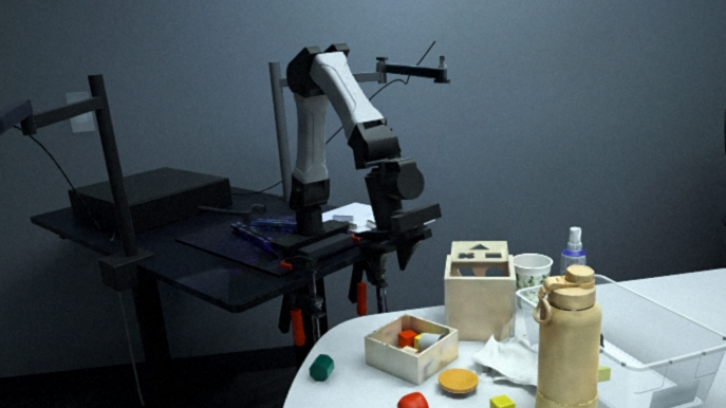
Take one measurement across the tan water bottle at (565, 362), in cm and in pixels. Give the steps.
Actual span ≈ 8.9 cm
Edge pixels: (538, 361), (598, 365)
Apparent span = √((598 − 538)² + (365 − 361)²) = 60 px
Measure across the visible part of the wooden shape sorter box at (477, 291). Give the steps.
Actual span ≈ 13.9 cm
Edge pixels: (444, 291), (515, 291)
Apparent span = 515 − 444 = 71 px
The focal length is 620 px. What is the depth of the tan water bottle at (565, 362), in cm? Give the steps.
Depth = focal length × actual span / apparent span = 620 × 8.9 / 60 = 92.0 cm
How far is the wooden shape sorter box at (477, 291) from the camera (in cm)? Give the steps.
Depth = focal length × actual span / apparent span = 620 × 13.9 / 71 = 121.4 cm
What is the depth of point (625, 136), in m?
2.390
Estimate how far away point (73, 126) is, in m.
2.238
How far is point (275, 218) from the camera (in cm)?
173.5
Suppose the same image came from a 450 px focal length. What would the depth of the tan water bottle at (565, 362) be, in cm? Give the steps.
Depth = focal length × actual span / apparent span = 450 × 8.9 / 60 = 66.8 cm
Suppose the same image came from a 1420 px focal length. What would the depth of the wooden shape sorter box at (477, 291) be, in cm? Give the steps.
Depth = focal length × actual span / apparent span = 1420 × 13.9 / 71 = 278.0 cm
